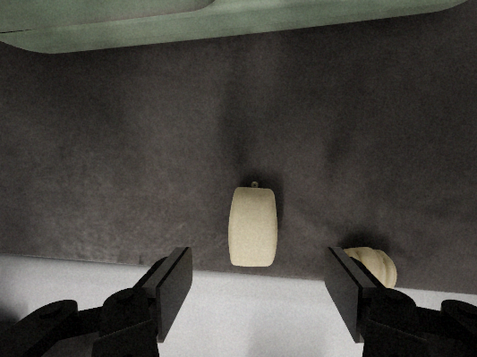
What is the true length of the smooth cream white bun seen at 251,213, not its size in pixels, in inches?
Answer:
It comes to about 2.6 inches.
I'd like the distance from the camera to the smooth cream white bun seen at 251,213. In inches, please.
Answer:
6.2 inches, roughly.
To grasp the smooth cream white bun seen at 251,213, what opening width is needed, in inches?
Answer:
Close to 1.4 inches.
